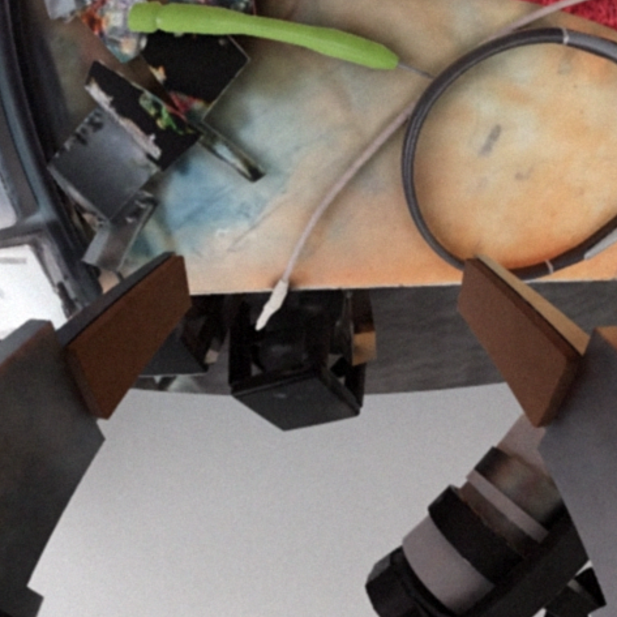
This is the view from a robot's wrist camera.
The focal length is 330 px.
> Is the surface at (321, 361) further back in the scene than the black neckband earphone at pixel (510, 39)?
yep
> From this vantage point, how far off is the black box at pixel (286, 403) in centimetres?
101.5 centimetres
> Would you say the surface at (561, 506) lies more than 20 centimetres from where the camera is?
nope
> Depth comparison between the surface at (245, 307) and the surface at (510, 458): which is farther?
the surface at (245, 307)
